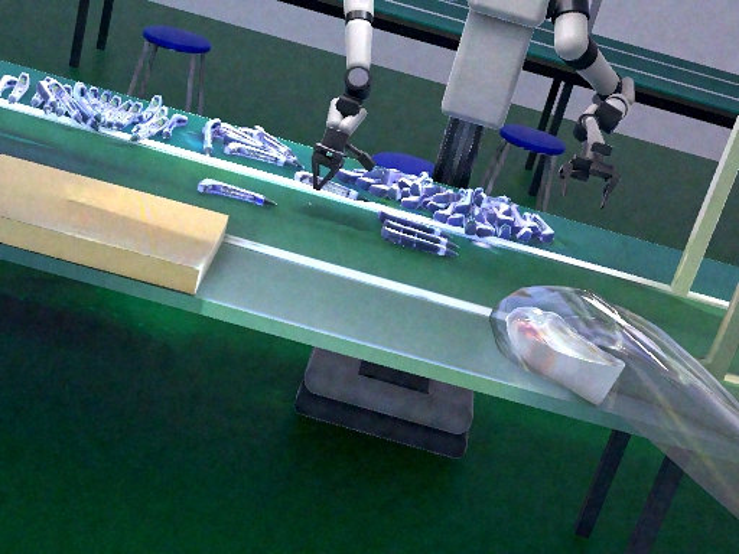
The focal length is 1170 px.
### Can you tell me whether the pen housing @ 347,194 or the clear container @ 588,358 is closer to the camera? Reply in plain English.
Comparing the pen housing @ 347,194 and the clear container @ 588,358, the smaller distance from the camera belongs to the clear container.

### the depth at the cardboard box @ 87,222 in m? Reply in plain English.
Looking through the camera, the cardboard box @ 87,222 is about 2.18 m away.

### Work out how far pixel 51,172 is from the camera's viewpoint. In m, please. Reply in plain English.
From where the picture was taken, pixel 51,172 is about 2.36 m away.

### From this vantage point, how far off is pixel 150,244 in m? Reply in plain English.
Relative to the camera, pixel 150,244 sits at a depth of 2.16 m.

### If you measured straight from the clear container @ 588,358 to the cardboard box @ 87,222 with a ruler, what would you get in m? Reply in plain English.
As the crow flies, the clear container @ 588,358 to the cardboard box @ 87,222 is 0.96 m.

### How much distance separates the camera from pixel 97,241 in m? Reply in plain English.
The z-distance from the camera to pixel 97,241 is 2.11 m.

